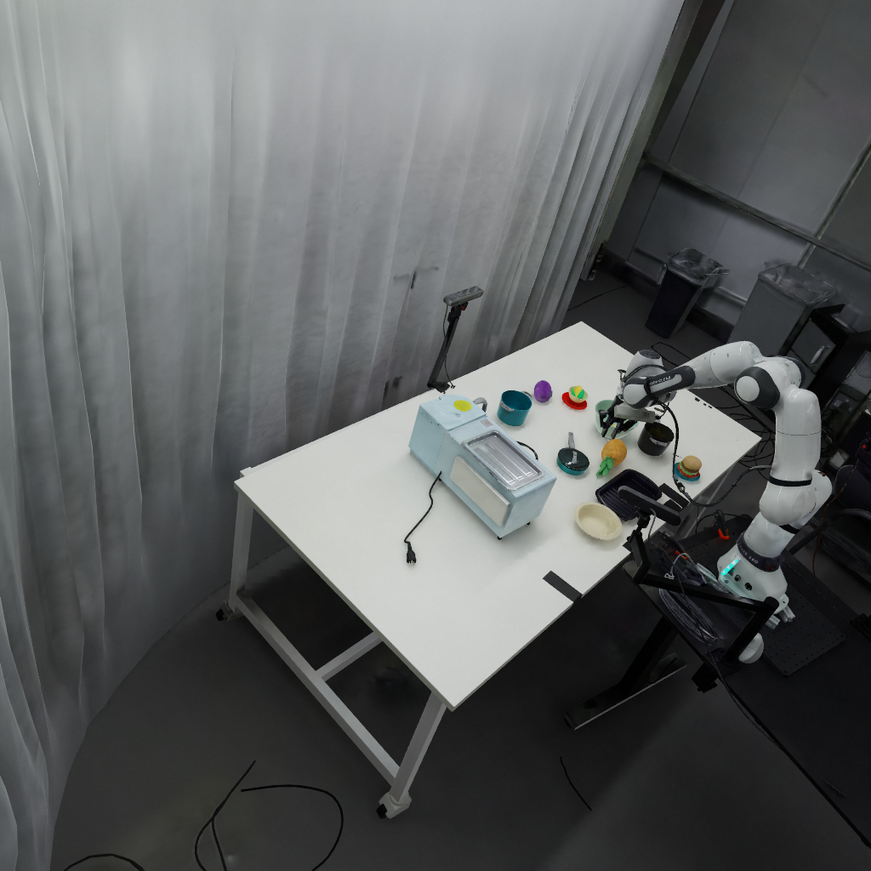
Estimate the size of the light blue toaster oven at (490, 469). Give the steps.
True size ≈ 49.8 cm
Opposite edges: (423, 403), (538, 516)
Apparent size = √((538 - 423)² + (516 - 403)²) = 161 px
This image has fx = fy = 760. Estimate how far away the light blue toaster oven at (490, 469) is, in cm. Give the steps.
Distance from the camera = focal length × true size / apparent size = 760 × 49.8 / 161 = 235.1 cm
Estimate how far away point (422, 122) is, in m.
2.208
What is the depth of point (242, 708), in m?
2.540
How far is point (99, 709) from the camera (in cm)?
241.3
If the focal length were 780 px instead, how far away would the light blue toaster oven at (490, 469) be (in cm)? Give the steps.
Distance from the camera = focal length × true size / apparent size = 780 × 49.8 / 161 = 241.3 cm
